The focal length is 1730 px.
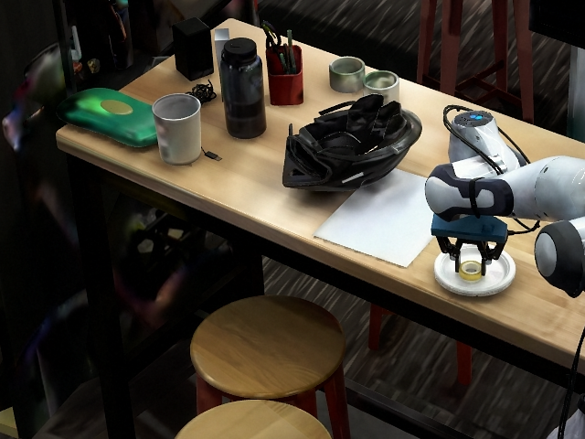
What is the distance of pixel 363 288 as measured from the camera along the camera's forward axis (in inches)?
133.61

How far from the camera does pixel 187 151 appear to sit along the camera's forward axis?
3617 millimetres

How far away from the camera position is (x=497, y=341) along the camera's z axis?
10.582ft

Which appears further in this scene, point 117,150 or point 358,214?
point 117,150

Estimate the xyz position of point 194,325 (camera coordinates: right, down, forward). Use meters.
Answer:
(-0.248, 0.266, 4.372)

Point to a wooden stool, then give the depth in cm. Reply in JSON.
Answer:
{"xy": [289, 371], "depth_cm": 357.7}

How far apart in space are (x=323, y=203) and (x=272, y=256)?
0.15 m

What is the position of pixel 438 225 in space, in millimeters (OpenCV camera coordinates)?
(261, 11, 3107)

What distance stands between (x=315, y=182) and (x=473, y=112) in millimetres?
478

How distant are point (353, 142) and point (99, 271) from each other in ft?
2.44

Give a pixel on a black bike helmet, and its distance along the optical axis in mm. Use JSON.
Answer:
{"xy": [344, 139], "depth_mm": 3567}

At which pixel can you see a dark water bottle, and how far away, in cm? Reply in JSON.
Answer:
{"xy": [241, 120], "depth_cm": 367.3}

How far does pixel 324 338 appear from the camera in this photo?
11.996ft

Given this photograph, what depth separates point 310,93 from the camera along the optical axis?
12.610 feet

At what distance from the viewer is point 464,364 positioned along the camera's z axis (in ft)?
14.43

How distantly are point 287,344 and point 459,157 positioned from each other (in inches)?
29.55

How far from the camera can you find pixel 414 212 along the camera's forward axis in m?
3.46

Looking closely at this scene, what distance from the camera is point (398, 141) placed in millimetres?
3465

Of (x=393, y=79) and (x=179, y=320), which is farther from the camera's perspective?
(x=179, y=320)

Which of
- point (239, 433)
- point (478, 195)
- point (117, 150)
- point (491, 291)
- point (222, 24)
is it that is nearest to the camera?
point (478, 195)
